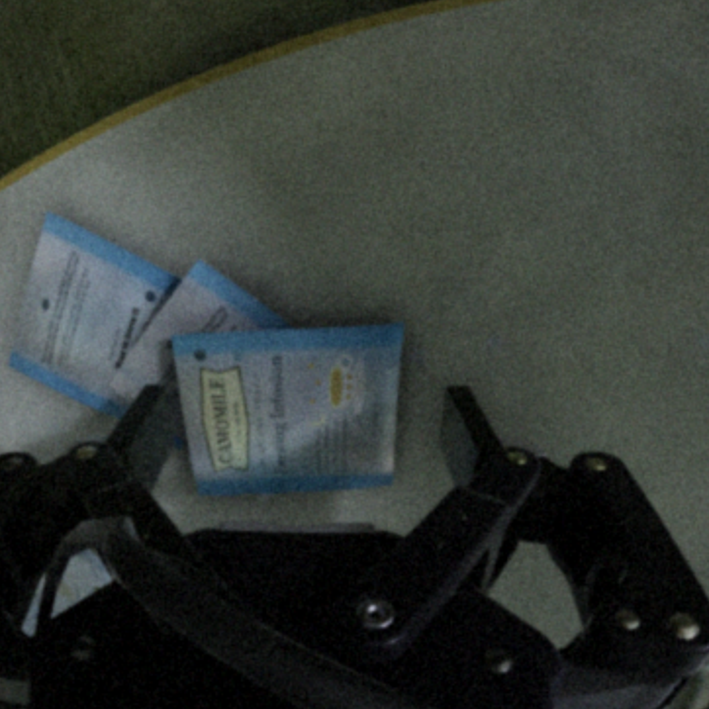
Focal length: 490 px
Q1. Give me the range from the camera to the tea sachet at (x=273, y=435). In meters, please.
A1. 0.169 metres

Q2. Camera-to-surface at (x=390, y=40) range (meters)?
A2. 0.129 metres

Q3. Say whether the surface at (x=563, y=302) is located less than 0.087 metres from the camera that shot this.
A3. no

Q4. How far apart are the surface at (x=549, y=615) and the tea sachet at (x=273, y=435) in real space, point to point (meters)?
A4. 0.180 metres

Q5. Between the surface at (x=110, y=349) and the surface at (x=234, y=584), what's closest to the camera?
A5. the surface at (x=234, y=584)

